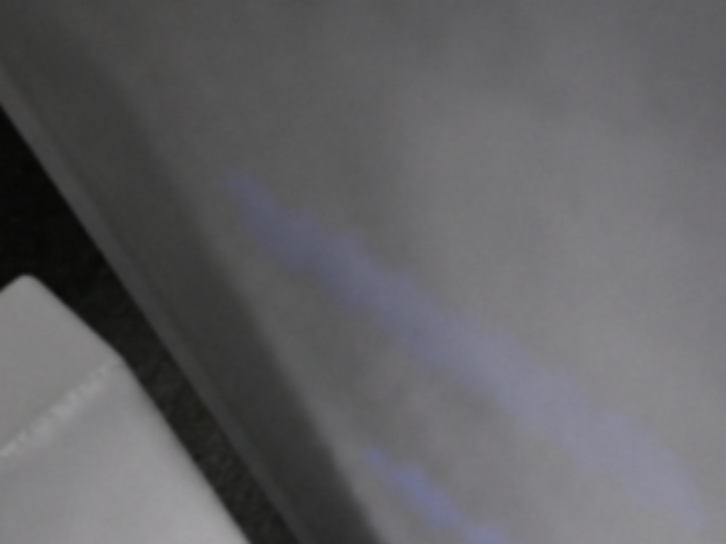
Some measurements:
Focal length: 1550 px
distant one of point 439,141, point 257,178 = point 257,178
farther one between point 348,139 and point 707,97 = point 348,139
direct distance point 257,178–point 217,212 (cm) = 2.4
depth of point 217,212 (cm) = 17.2
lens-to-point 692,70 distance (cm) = 7.2
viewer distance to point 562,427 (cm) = 12.8
